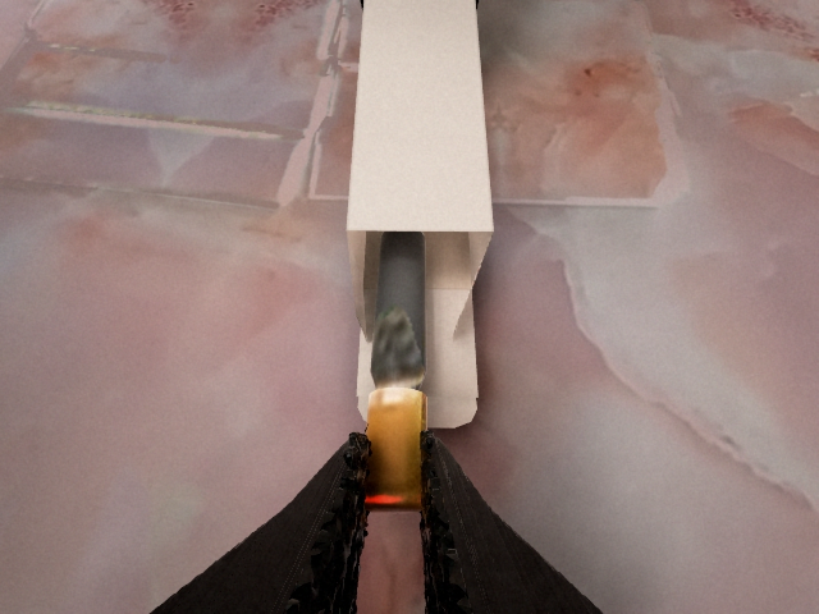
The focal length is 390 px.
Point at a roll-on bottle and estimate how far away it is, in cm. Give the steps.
Pixel: (397, 265)
Endpoints: (370, 371), (426, 372)
Size in pixels = √((426 − 370)² + (372 − 371)²) = 56 px
Physical size ≈ 1.6 cm
Distance = focal length × physical size / size in pixels = 390 × 1.6 / 56 = 11.1 cm
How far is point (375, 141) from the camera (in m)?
0.116
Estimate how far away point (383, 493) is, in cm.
8.8
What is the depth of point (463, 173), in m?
0.112
